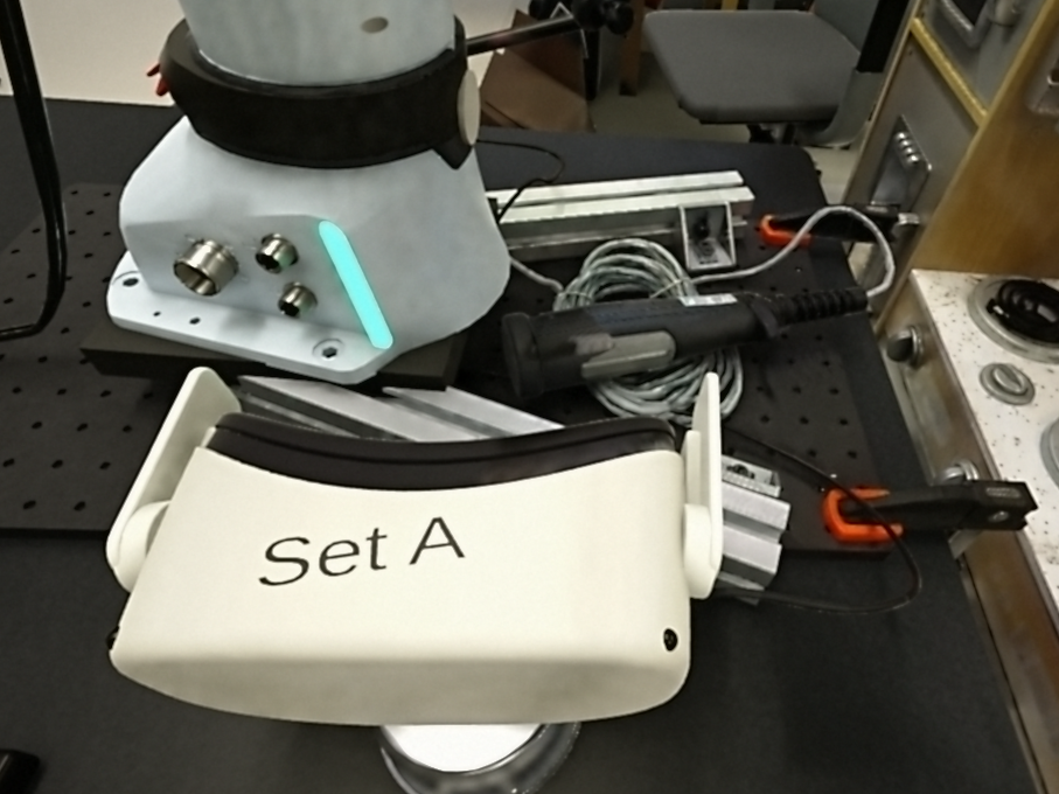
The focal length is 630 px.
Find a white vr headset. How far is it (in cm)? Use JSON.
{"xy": [605, 568], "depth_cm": 18.0}
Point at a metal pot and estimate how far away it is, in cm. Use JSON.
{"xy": [531, 752], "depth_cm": 24.3}
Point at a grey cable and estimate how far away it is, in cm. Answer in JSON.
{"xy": [653, 274], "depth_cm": 46.1}
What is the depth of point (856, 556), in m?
0.351
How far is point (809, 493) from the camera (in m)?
0.368
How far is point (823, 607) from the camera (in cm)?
23.4
